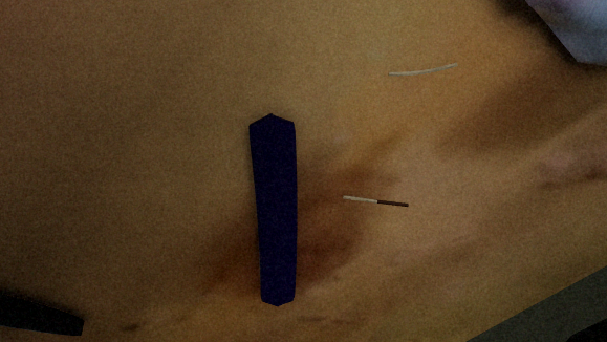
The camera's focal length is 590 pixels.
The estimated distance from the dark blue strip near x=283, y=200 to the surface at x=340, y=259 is 3.6 cm.
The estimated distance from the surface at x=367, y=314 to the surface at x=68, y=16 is 13.6 cm.
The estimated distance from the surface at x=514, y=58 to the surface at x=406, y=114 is 2.7 cm.
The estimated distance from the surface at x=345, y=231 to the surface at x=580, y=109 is 6.9 cm.
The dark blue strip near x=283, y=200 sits 15.3 cm from the camera.
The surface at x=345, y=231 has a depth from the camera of 16.9 cm.
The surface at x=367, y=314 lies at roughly 20.2 cm from the camera.
